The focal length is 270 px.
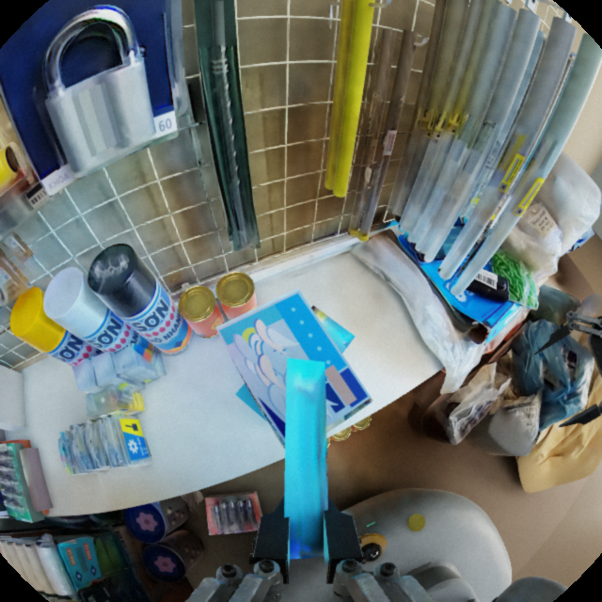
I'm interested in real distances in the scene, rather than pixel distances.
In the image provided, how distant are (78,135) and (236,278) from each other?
1.009ft

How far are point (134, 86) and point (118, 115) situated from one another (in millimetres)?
15

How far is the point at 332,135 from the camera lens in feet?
0.847

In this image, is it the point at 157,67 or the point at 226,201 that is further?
the point at 226,201

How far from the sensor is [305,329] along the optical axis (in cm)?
27.6

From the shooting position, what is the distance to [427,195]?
1.037 ft

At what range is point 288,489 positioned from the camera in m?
0.101

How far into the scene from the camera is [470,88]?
18.3 cm

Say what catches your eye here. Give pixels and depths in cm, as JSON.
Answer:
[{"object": "yellow tube", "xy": [338, 97], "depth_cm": 21.6}, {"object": "spray can", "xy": [161, 326], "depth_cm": 30.8}, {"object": "bagged tube", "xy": [470, 67], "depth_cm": 16.4}]

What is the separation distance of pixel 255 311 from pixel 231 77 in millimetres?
229

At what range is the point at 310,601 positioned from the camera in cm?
26.7

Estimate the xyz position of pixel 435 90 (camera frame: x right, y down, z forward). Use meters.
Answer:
(0.155, -0.243, 0.219)

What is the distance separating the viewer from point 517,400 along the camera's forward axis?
49.7 centimetres

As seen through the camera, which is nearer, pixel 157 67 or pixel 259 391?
pixel 157 67

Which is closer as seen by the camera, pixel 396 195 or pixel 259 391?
pixel 259 391

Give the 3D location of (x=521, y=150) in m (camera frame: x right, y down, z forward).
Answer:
(0.212, -0.145, 0.169)

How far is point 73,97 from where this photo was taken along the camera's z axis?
0.059 metres

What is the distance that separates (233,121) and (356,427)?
0.669 meters
